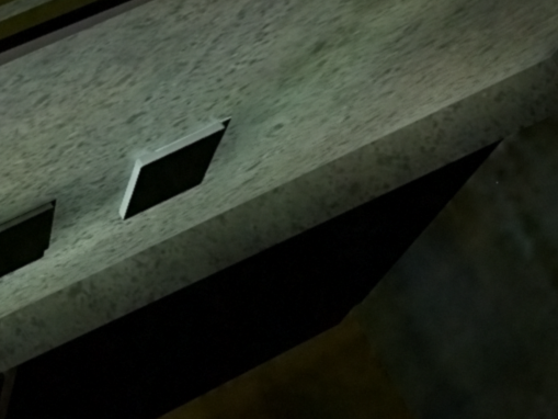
Question: What's the depth of the surface at [348, 389] in this frame? Round it.
Answer: 2.3 meters

Question: How far away from the viewer does the surface at [213, 205] sit? Round it.
Answer: 1.4 meters

Question: does the surface at [309, 323] exceed 5 meters in distance from the camera
Reply YES or NO.
Answer: NO

Question: What's the length of the vector from the surface at [213, 205] to the surface at [394, 328]? Round it.
Answer: 0.9 meters

Question: Compute the depth of the surface at [111, 392] in camera coordinates. Round it.
Answer: 1.8 meters

Question: distance from the surface at [309, 323] to the surface at [111, 392]? Round it.
Answer: 0.4 meters

Question: Camera distance of the surface at [394, 328]? Round it.
Answer: 2.2 meters

Question: Estimate the camera's range to the surface at [236, 305]. Round it.
Answer: 1.8 meters

